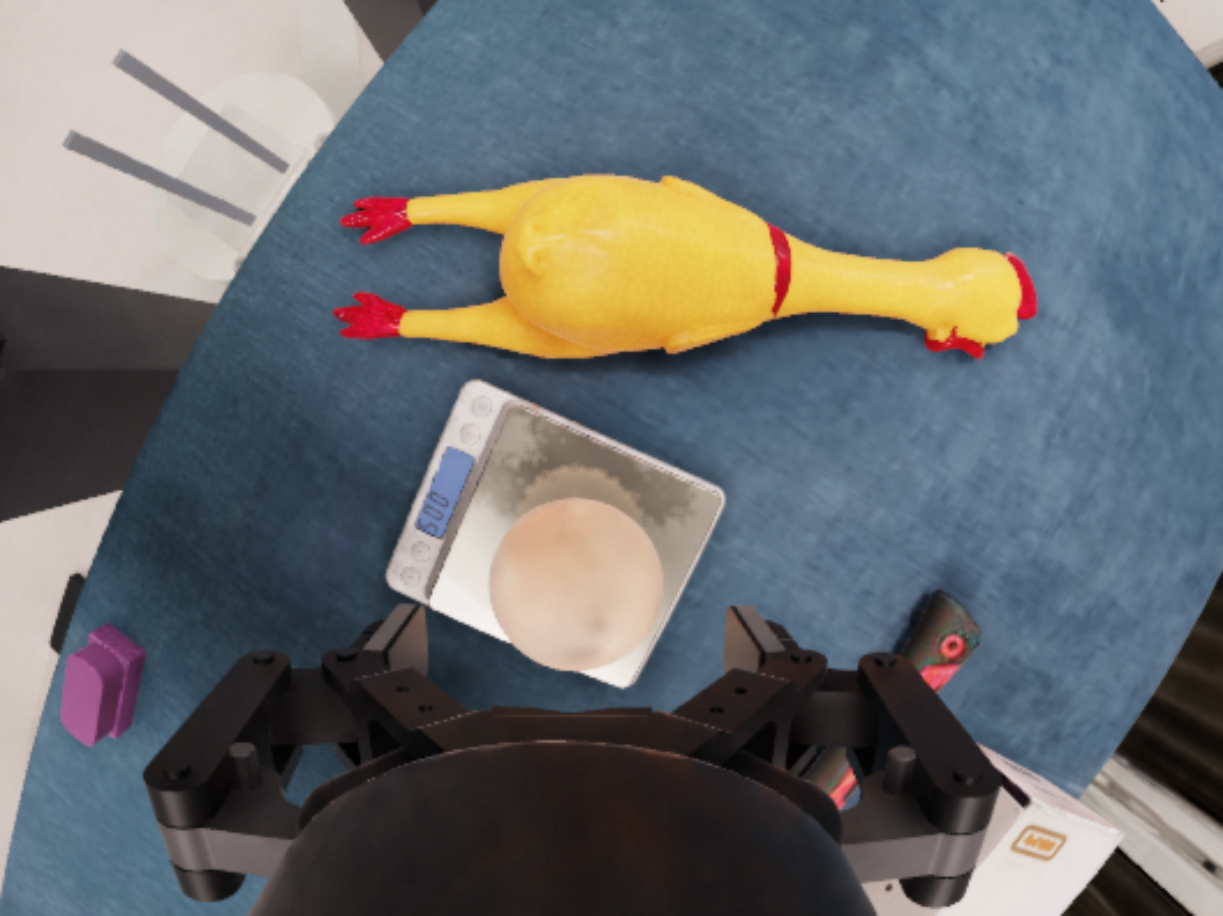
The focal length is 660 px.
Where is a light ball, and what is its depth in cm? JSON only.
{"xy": [562, 553], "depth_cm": 20.8}
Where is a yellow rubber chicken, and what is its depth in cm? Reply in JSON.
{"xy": [641, 260], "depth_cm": 22.7}
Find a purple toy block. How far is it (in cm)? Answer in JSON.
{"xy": [89, 706], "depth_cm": 26.0}
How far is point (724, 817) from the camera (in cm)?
5.0
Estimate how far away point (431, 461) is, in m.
0.283
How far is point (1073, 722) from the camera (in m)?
0.299
